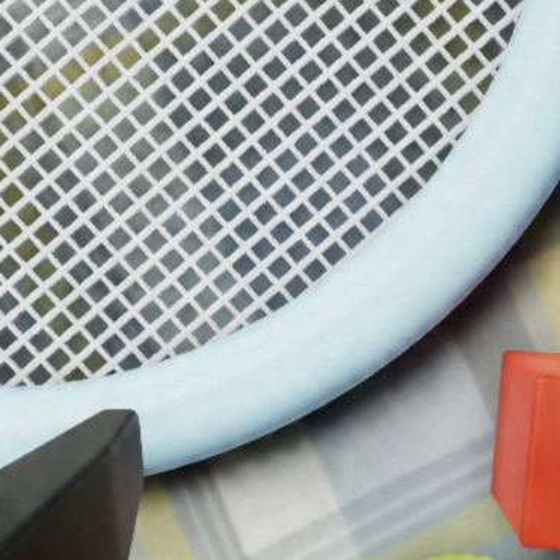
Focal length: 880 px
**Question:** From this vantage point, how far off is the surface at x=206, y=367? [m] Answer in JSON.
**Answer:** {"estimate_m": 0.154}

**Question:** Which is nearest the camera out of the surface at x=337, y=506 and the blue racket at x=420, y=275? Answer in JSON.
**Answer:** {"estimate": "blue racket at x=420, y=275"}

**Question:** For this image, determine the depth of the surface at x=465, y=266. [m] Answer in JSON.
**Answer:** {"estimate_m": 0.150}

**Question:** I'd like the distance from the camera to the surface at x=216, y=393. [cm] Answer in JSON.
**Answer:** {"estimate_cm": 15.3}

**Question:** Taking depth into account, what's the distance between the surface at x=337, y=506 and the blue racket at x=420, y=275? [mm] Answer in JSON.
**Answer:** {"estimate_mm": 52}

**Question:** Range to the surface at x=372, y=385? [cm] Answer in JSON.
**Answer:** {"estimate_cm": 17.0}

